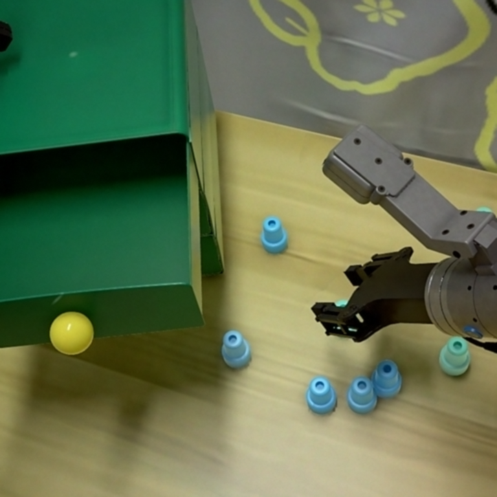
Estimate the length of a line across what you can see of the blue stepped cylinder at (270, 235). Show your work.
True size ≈ 2.7 cm
Opposite edges: (260, 235), (287, 235)
Size in the image = 287 - 260 = 27 px
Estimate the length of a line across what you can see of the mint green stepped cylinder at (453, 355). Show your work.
True size ≈ 2.6 cm
Opposite edges: (440, 355), (469, 355)
Size in the image = 469 - 440 = 29 px
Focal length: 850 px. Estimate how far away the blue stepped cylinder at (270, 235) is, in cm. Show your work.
Depth = focal length × true size / size in the image = 850 × 2.7 / 27 = 85.0 cm
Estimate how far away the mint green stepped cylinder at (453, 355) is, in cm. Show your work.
Depth = focal length × true size / size in the image = 850 × 2.6 / 29 = 76.2 cm
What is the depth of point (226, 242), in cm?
87.7
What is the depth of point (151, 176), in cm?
73.2
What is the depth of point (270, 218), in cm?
84.0
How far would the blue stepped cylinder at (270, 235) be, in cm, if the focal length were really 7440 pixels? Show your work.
Depth = focal length × true size / size in the image = 7440 × 2.7 / 27 = 744.0 cm
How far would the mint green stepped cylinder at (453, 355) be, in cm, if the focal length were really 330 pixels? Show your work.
Depth = focal length × true size / size in the image = 330 × 2.6 / 29 = 29.6 cm
